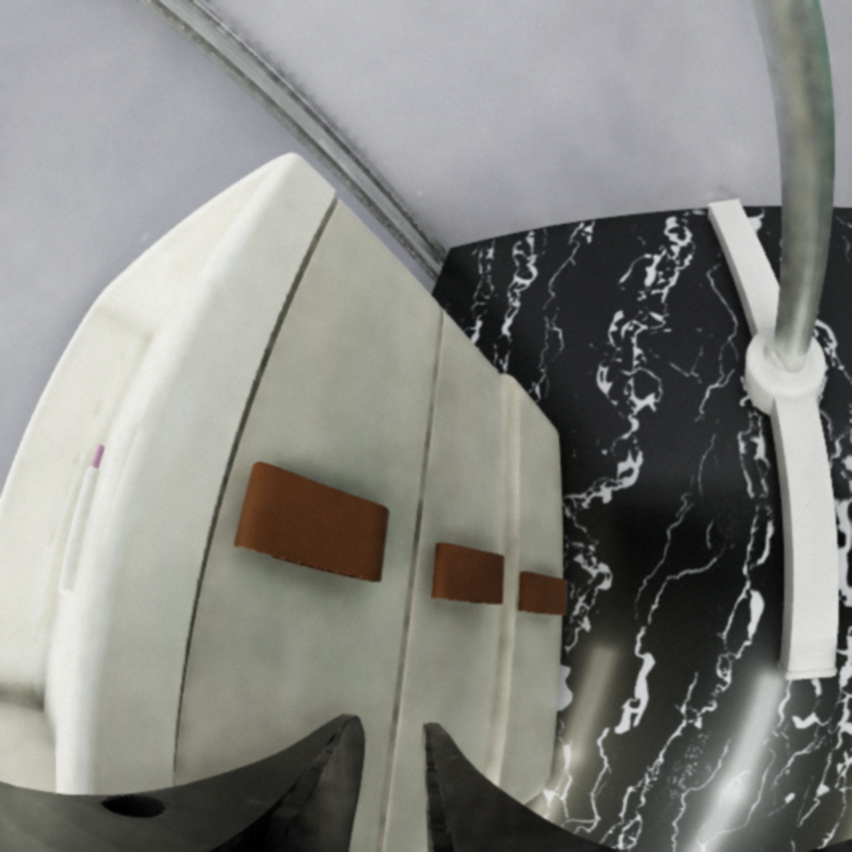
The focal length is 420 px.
Only counting the approach direction, the white pen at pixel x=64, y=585 is forward of the fingertip plane by 4.1 cm.
The planar move that aligns the end effector with the clothes rack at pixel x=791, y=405 is 22.8 cm to the right and 5.2 cm up.
You point straight at the spot at pixel x=607, y=139 after moving 16.7 cm to the right and 25.4 cm up.
The spot at pixel x=558, y=201 sits 44.1 cm from the gripper's fingertips.
Right now, the spot at pixel x=522, y=515 is 14.8 cm from the gripper tips.
